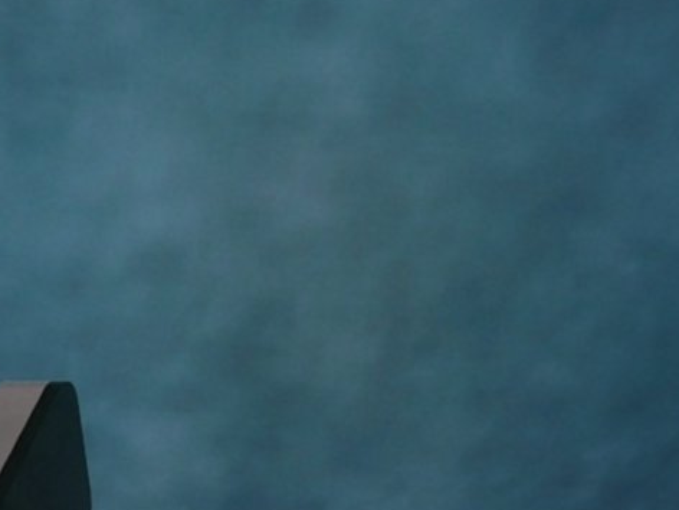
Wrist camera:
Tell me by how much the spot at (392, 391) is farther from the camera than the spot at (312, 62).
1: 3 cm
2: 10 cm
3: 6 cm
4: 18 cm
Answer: 1
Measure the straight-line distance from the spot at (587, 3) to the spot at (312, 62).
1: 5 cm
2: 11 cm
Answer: 1
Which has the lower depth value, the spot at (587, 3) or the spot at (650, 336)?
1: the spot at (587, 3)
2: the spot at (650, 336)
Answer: 1
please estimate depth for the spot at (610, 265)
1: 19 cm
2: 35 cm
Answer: 1
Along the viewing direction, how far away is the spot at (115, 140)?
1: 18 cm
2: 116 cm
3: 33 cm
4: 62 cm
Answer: 1
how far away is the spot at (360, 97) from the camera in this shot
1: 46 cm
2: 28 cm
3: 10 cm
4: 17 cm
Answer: 4
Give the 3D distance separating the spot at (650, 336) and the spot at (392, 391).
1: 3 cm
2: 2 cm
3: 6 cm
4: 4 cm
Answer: 3
